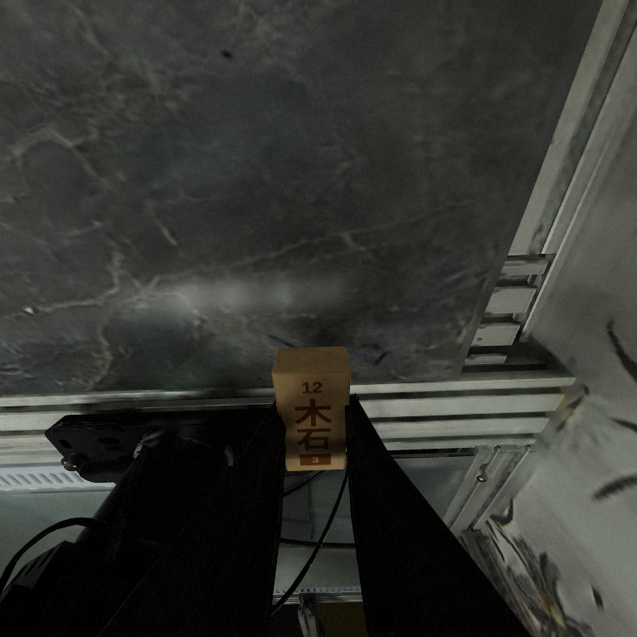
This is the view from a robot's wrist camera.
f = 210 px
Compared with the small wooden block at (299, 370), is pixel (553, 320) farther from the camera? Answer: yes
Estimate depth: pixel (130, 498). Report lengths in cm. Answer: Its depth is about 11.1 cm.
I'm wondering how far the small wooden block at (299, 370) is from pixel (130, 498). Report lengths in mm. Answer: Best guess: 123 mm.
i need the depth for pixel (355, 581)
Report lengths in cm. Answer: 36.5 cm or so.
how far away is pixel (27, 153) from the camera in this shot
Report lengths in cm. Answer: 10.3 cm.
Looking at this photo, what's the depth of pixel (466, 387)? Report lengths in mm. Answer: Roughly 178 mm.
